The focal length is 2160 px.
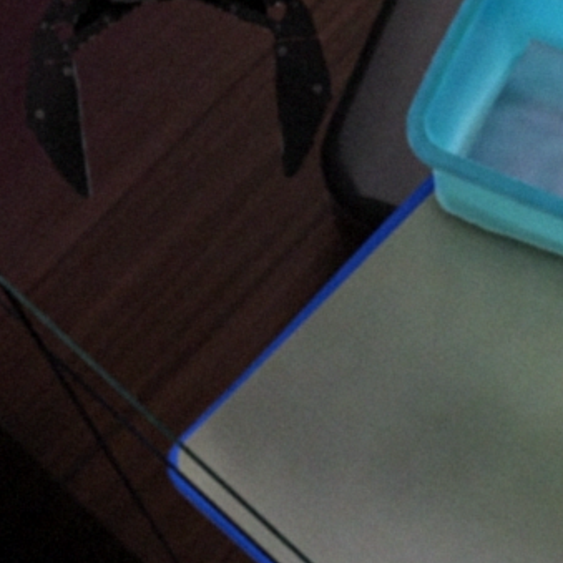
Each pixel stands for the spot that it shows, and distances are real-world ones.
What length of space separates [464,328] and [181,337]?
2.702ft

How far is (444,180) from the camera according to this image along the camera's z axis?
128.9 cm

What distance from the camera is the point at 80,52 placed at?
2241 mm

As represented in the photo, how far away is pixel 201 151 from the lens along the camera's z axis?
7.156 feet

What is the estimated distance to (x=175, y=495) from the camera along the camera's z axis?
6.732 ft

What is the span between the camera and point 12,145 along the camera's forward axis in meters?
2.212

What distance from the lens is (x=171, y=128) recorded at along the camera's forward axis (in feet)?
7.202

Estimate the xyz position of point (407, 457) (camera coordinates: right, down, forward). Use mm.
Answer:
(76, 105, 1289)

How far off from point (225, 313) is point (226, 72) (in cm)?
26.2

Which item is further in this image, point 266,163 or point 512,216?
point 266,163

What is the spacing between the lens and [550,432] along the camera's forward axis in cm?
128.3

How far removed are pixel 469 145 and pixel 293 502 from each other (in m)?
0.252

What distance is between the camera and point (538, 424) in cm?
128.6

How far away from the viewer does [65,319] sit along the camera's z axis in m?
2.134

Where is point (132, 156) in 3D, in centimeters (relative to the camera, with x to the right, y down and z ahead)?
(-15.1, -12.6, 218.9)

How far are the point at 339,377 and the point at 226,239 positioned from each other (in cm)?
84.0

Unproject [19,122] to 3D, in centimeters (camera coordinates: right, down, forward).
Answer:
(-26.8, -16.3, 222.1)

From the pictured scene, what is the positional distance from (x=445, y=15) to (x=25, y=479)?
614 millimetres

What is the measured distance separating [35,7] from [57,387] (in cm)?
42.2

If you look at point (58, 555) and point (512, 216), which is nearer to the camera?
point (512, 216)

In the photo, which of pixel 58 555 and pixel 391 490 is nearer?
pixel 391 490
